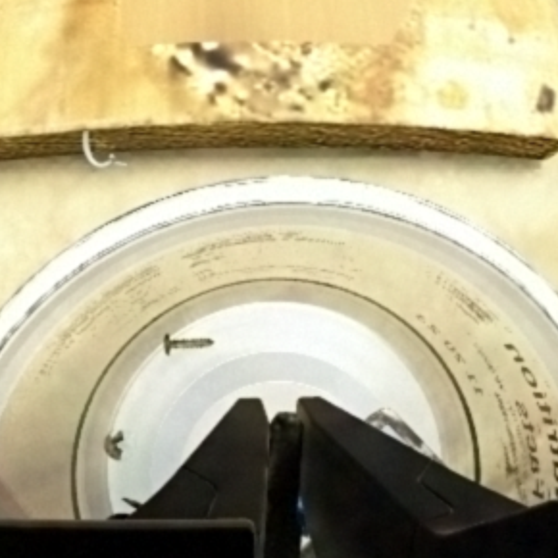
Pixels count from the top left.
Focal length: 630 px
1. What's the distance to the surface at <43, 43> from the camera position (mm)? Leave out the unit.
134
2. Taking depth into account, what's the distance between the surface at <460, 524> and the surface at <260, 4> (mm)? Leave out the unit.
119
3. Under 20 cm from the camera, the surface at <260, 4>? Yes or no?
yes
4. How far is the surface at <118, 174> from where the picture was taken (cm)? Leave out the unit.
15.3
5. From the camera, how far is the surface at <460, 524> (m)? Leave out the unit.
0.059
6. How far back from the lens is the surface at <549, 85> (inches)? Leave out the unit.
5.5
